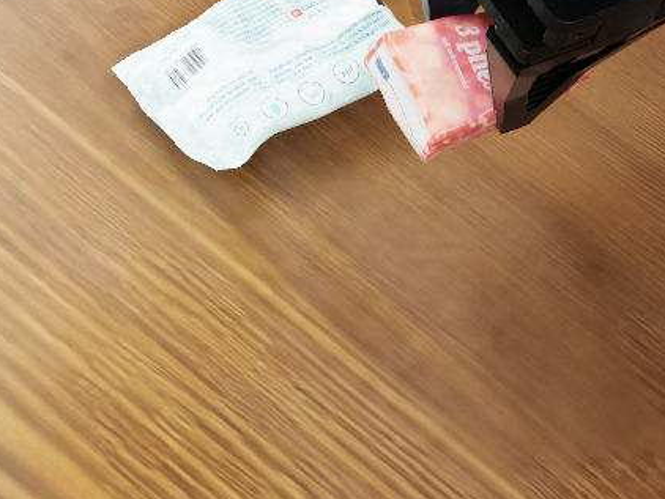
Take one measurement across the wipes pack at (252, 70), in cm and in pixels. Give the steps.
Actual span ≈ 11.4 cm
Edges: (157, 123), (380, 0)
Apparent span = √((380 - 157)² + (123 - 0)²) = 255 px
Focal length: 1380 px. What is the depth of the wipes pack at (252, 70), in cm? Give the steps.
Distance = focal length × actual span / apparent span = 1380 × 11.4 / 255 = 61.7 cm
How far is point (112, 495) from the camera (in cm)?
52.7
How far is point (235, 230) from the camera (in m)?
0.588
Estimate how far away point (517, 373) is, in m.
0.579
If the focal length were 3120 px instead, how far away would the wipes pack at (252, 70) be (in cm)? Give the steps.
Distance = focal length × actual span / apparent span = 3120 × 11.4 / 255 = 139.5 cm
